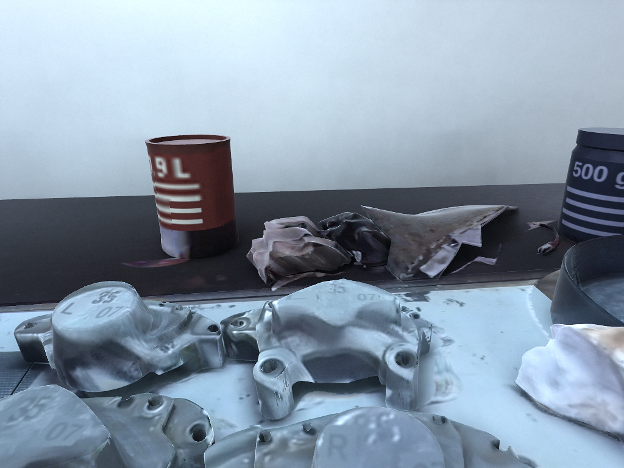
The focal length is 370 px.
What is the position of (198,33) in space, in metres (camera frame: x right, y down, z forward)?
(-0.176, -0.313, 0.577)

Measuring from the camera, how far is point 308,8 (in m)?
0.581

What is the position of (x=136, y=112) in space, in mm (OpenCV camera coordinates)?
(-288, -199, 608)

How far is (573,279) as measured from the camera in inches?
12.90

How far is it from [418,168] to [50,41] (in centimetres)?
63.2

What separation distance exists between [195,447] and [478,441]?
124 millimetres

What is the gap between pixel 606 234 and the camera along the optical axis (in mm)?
407

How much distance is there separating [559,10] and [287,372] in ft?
2.458

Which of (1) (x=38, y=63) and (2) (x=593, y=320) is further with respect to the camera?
(1) (x=38, y=63)

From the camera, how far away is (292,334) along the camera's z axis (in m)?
0.211

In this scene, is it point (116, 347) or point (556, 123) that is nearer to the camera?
point (116, 347)

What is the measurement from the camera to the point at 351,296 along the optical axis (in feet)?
0.727

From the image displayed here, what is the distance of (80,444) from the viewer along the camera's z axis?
13.1 centimetres

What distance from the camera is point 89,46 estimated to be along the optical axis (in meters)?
0.567

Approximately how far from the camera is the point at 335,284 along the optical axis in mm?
235

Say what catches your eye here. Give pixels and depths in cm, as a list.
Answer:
- crumpled rag (295, 252): 33.4 cm
- silver brake caliper (125, 334): 20.7 cm

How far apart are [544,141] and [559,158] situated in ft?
0.172
